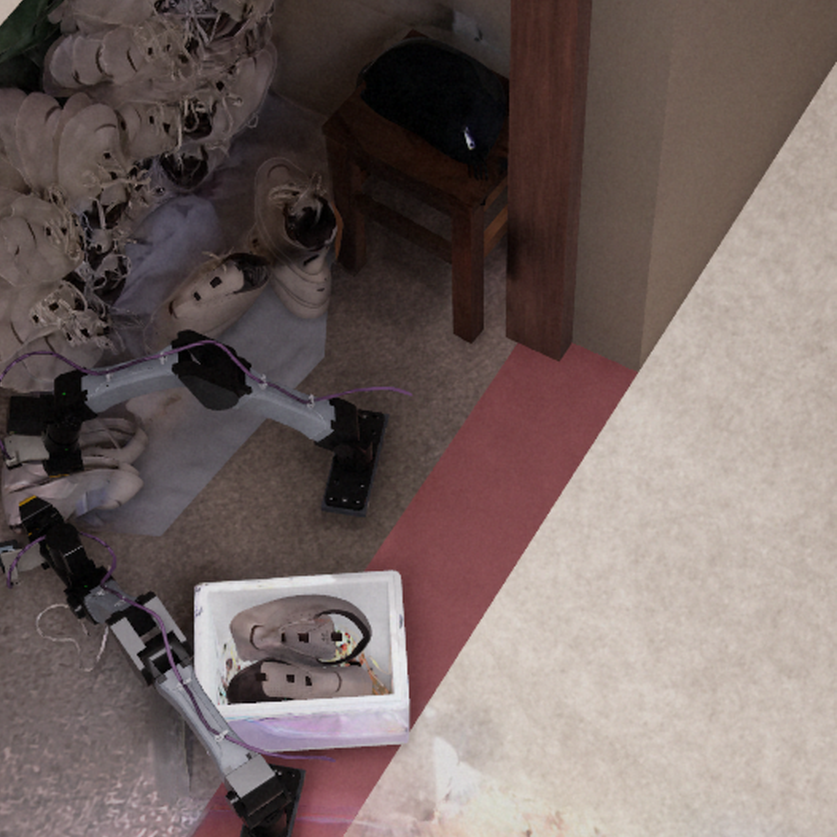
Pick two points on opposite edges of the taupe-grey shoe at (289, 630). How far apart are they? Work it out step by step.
Physical size: about 24.2 cm
Edge pixels: (229, 630), (371, 630)
Size in pixels = 371 - 229 = 142 px
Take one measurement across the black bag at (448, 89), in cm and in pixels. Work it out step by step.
Physical size: about 17.1 cm
Edge pixels: (417, 135), (470, 57)
Size in pixels = sqrt((470 - 417)^2 + (135 - 57)^2) = 94 px
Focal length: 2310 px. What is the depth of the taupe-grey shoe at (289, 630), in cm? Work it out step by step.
Depth = focal length * physical size / size in pixels = 2310 * 24.2 / 142 = 393.7 cm
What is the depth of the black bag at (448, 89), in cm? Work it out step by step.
Depth = focal length * physical size / size in pixels = 2310 * 17.1 / 94 = 420.2 cm
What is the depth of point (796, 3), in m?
4.11
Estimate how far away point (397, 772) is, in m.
3.88
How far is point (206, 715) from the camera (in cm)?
365.4
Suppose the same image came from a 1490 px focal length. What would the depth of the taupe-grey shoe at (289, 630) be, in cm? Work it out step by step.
Depth = focal length * physical size / size in pixels = 1490 * 24.2 / 142 = 253.9 cm
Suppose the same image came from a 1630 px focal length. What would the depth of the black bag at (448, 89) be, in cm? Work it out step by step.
Depth = focal length * physical size / size in pixels = 1630 * 17.1 / 94 = 296.5 cm
